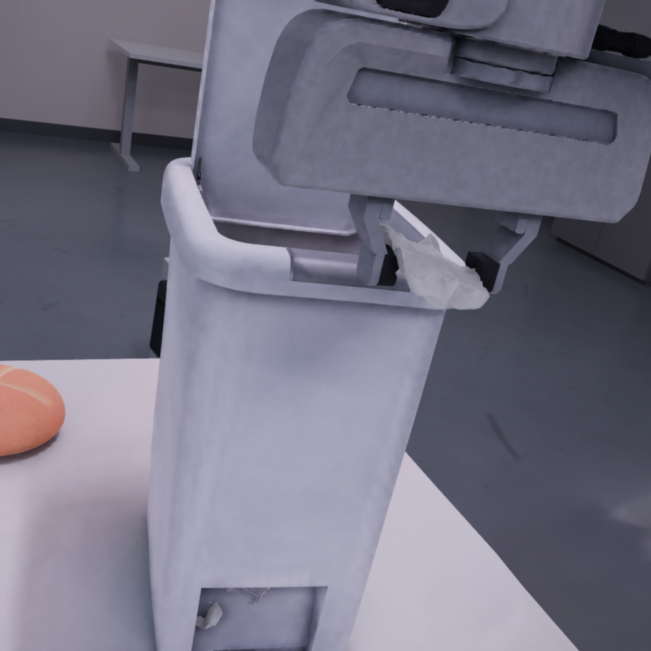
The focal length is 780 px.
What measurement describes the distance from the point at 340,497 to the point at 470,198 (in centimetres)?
26.6

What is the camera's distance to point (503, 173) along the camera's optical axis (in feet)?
1.216

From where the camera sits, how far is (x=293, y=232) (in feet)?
2.309

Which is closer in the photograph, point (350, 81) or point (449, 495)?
point (350, 81)

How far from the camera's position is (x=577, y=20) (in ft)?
1.063

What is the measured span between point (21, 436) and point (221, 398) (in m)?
0.385

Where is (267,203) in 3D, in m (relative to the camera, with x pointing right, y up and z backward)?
(-0.048, 0.102, -0.656)

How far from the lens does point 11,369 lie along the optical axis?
0.872 m

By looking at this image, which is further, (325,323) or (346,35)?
(325,323)

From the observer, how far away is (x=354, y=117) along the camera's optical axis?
33.5cm

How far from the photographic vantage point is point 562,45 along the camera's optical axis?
32.6 cm

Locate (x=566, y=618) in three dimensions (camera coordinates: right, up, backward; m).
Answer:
(0.577, -0.702, -1.879)

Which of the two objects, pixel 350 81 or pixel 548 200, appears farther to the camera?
pixel 548 200

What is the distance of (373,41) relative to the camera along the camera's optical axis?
31.5 cm

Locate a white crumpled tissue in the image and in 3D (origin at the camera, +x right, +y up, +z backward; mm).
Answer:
[435,274], at (51, 24, -365)

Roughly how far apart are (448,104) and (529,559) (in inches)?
75.56

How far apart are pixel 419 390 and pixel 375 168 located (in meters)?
0.227

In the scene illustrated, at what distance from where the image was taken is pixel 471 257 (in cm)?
41.2
